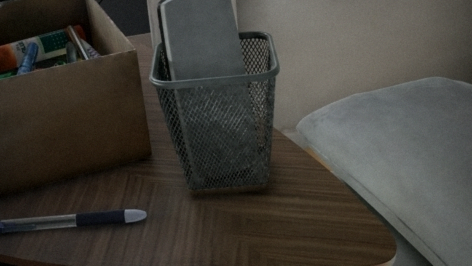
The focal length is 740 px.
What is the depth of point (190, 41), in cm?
59.5
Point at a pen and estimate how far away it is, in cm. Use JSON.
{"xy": [5, 226], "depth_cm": 58.7}
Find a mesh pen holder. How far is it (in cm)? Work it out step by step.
Location: (247, 183)
Edge pixels: (164, 118), (274, 109)
Span in the image = √((274 − 164)² + (118 − 109)²) = 110 px
Actual span ≈ 9.0 cm
Depth = focal length × actual span / span in the image = 740 × 9.0 / 110 = 60.5 cm
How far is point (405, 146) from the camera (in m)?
1.087
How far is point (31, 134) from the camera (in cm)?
62.8
